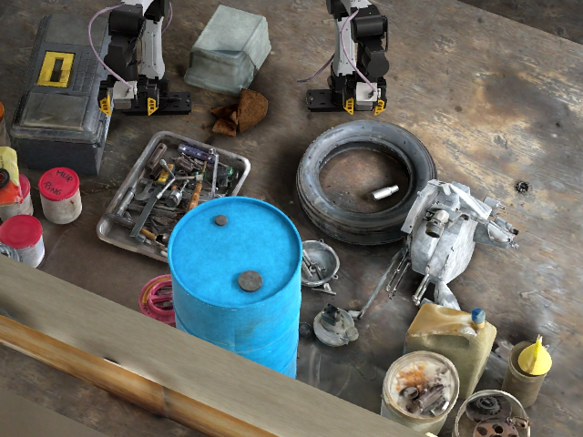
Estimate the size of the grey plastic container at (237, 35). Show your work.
True span ≈ 24.8 cm
Edge pixels: (218, 92), (241, 10)
Span in the image = √((241 - 218)² + (92 - 10)²) = 85 px
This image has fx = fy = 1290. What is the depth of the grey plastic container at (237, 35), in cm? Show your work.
Distance = focal length · true span / span in the image = 1290 · 24.8 / 85 = 376.4 cm
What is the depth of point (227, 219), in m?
2.815
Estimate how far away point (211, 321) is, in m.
2.751
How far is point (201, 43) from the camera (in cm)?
366.7
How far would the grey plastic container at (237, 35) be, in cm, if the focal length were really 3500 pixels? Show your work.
Distance = focal length · true span / span in the image = 3500 · 24.8 / 85 = 1021.2 cm
